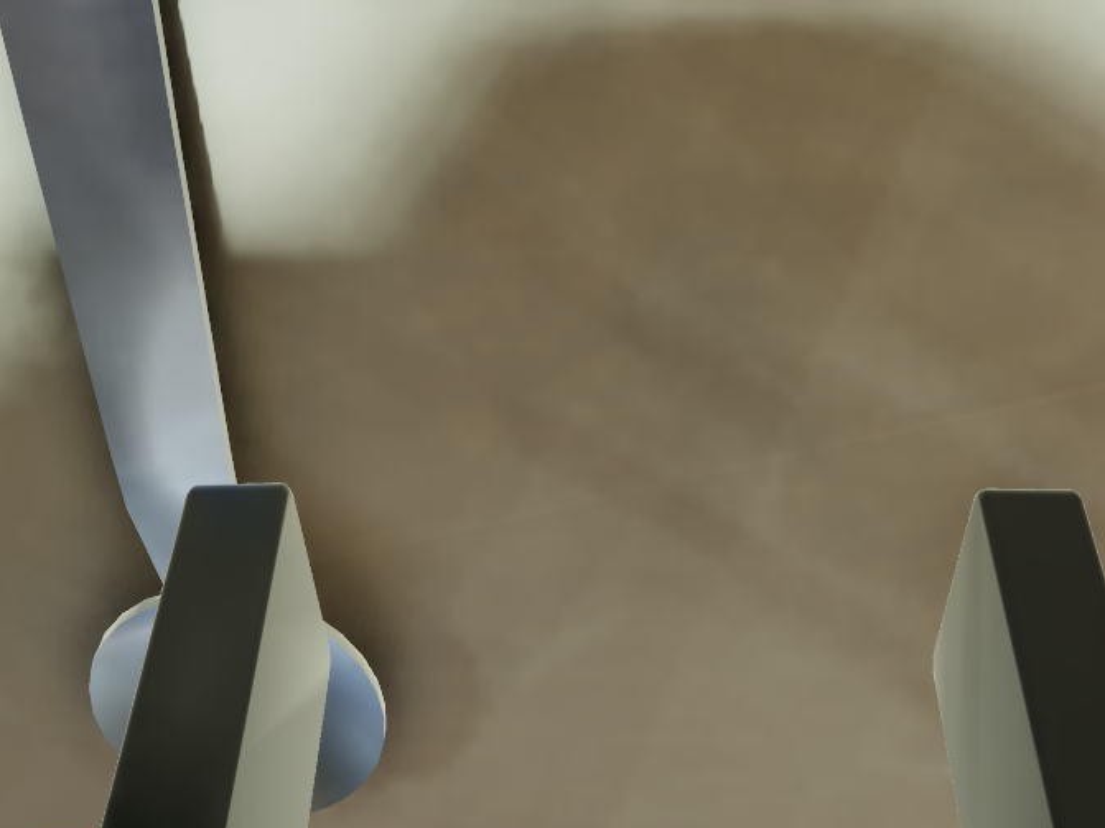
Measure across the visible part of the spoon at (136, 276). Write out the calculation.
True size: about 1.3 cm
Edge pixels: (69, 293), (198, 261)
Apparent size = sqrt((198 - 69)^2 + (293 - 261)^2) = 133 px
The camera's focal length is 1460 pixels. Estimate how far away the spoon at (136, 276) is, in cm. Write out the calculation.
Depth = focal length * true size / apparent size = 1460 * 1.3 / 133 = 14.3 cm
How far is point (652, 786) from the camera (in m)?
0.201
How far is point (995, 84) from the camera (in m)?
0.126
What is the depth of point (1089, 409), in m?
0.153
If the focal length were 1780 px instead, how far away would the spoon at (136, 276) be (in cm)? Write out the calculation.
Depth = focal length * true size / apparent size = 1780 * 1.3 / 133 = 17.4 cm
